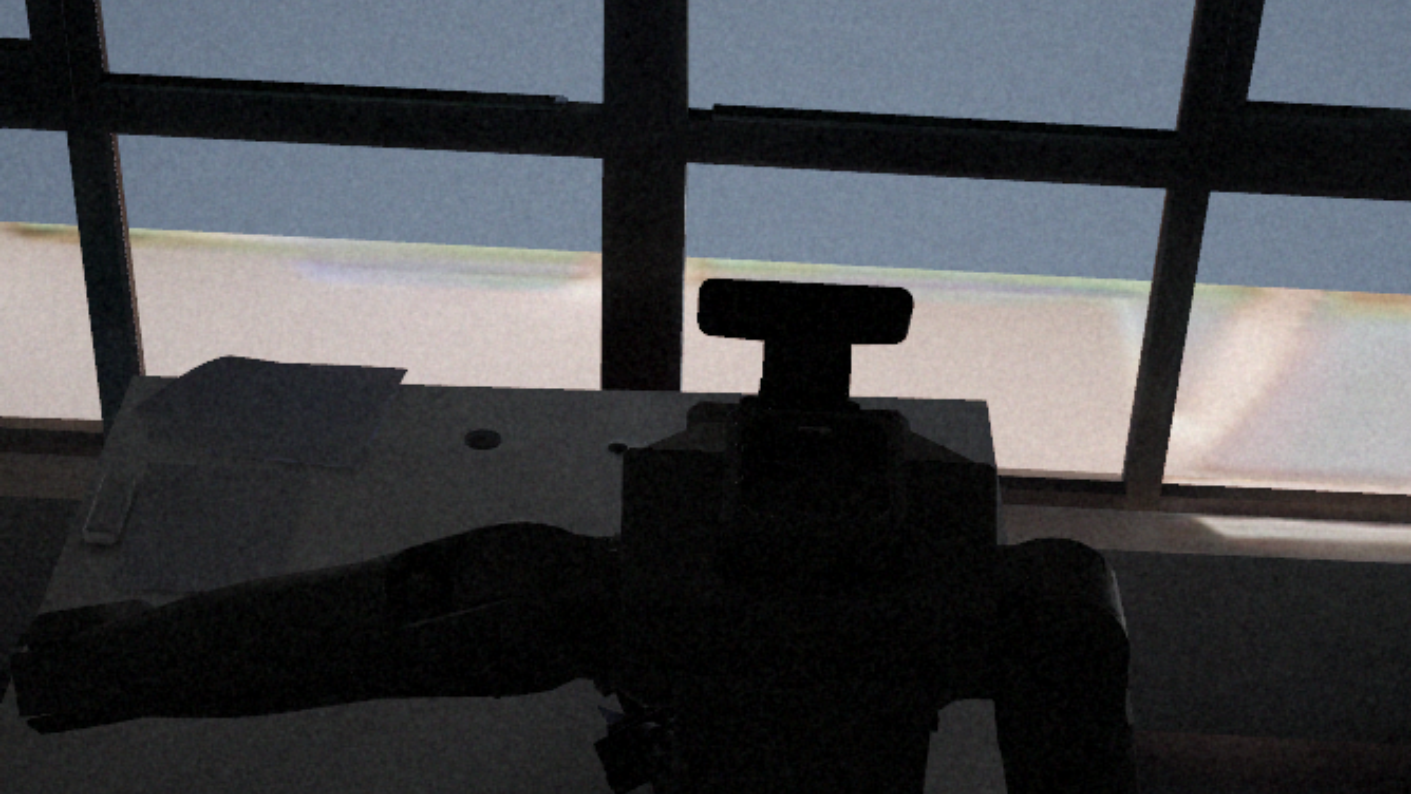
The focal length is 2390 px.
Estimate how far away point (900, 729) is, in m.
1.713
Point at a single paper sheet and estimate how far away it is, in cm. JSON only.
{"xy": [170, 520], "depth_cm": 304.6}
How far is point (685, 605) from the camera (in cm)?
165.4
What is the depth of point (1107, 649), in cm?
190.9
